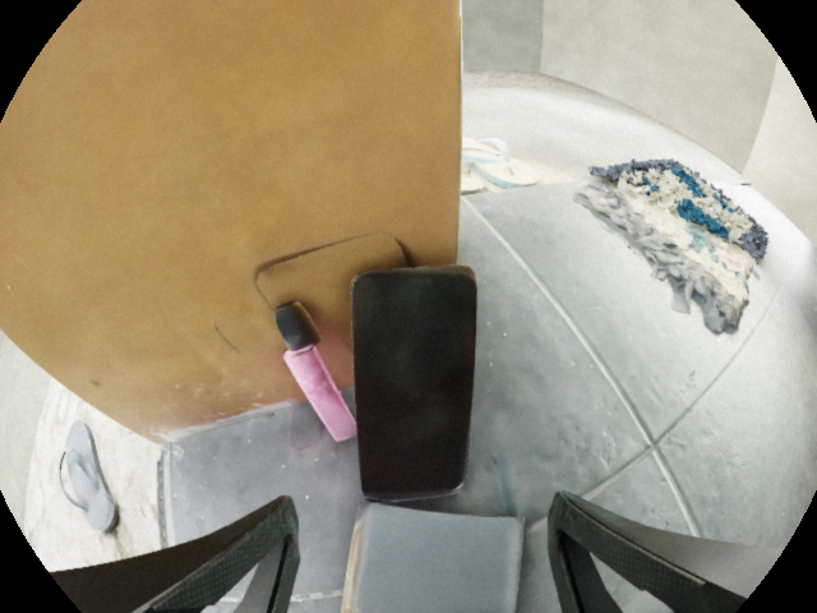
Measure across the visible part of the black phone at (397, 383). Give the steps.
Real size ≈ 6.7 cm
Opposite edges: (353, 385), (473, 382)
Apparent size = √((473 - 353)² + (385 - 382)²) = 120 px
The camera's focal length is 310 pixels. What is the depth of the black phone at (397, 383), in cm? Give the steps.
Distance from the camera = focal length × real size / apparent size = 310 × 6.7 / 120 = 17.3 cm
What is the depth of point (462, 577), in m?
0.131
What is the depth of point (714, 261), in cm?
31.2
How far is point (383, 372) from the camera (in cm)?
16.3
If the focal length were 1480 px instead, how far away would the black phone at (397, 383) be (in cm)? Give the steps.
Distance from the camera = focal length × real size / apparent size = 1480 × 6.7 / 120 = 82.6 cm
